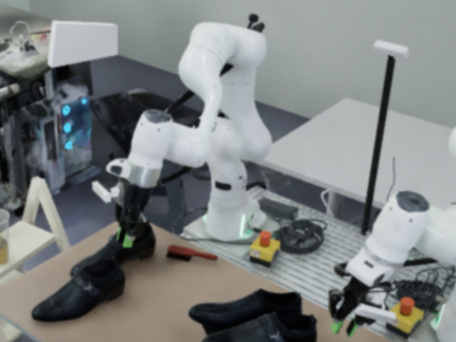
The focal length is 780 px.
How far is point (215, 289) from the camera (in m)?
2.17
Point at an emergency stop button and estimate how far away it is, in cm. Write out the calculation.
Position in the image: (404, 315)
Endpoints: (392, 331), (414, 307)
Size in the image = √((414 − 392)² + (331 − 307)²) = 33 px
Real size ≈ 9.3 cm
Distance from the camera = focal length × real size / size in the image = 780 × 9.3 / 33 = 219.8 cm
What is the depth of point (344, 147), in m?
2.94
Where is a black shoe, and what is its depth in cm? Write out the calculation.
Position in the image: (105, 277)
Endpoints: (32, 318), (123, 269)
Size in the image = √((123 − 32)² + (318 − 269)²) = 103 px
Real size ≈ 27.6 cm
Distance from the camera = focal length × real size / size in the image = 780 × 27.6 / 103 = 209.0 cm
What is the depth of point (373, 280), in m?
1.57
